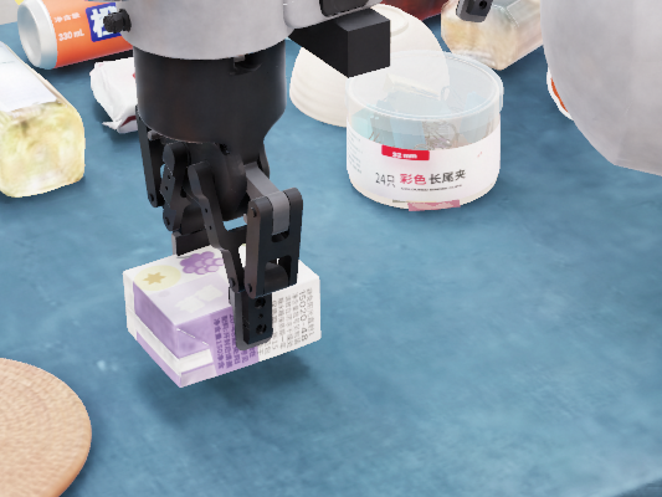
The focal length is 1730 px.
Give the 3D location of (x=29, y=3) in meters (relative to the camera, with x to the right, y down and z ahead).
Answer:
(-0.220, -0.179, 1.260)

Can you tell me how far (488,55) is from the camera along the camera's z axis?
4.178ft

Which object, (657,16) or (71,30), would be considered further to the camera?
(71,30)

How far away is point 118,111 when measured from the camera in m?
1.177

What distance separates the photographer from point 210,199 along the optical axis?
2.833 feet

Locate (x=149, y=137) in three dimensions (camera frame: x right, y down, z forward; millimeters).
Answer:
(-97, -59, 920)

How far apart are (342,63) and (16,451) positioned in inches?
10.11

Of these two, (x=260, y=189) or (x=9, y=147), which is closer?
(x=260, y=189)

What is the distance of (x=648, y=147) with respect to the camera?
1.562ft

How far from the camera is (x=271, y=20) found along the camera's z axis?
81.2cm

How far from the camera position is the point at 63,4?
4.132 feet

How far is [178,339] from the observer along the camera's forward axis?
880mm

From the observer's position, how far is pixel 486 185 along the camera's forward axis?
3.641 feet

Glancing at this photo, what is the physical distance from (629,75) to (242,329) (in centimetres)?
46.4

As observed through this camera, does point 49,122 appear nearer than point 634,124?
No

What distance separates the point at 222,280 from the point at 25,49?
0.447m

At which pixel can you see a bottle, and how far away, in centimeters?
(42, 154), 111.8 centimeters

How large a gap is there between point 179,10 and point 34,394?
24.2cm
